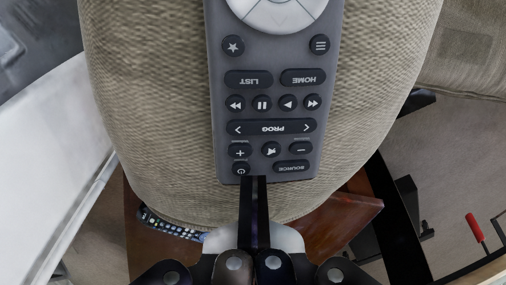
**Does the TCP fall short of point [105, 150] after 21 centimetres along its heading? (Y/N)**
N

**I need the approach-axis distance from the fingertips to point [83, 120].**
About 4.7 inches

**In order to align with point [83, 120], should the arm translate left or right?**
Left

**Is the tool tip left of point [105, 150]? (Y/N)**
N

